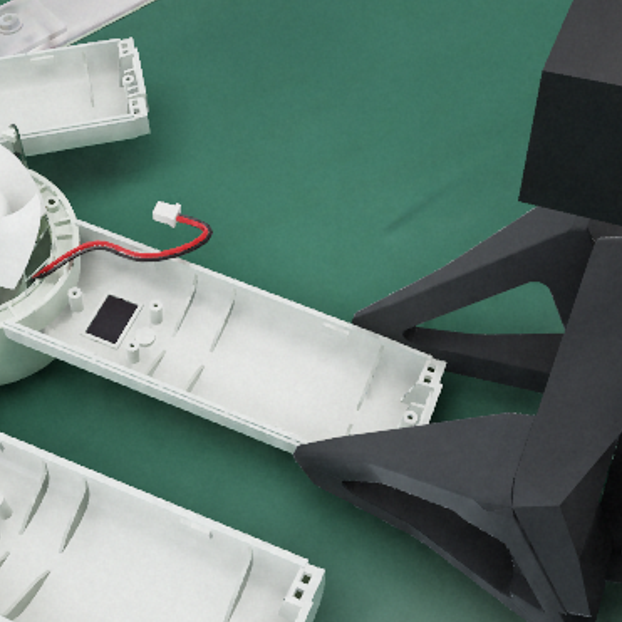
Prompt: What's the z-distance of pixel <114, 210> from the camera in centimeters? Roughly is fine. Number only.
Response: 32

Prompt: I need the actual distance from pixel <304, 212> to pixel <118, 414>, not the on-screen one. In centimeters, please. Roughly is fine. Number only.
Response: 10

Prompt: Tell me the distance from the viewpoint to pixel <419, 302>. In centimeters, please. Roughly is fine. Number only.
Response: 24

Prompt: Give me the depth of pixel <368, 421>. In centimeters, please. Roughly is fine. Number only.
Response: 25

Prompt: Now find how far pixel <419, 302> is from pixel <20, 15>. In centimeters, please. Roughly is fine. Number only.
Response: 24

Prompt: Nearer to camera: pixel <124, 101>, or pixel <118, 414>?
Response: pixel <118, 414>

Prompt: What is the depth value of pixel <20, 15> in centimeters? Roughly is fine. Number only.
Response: 38

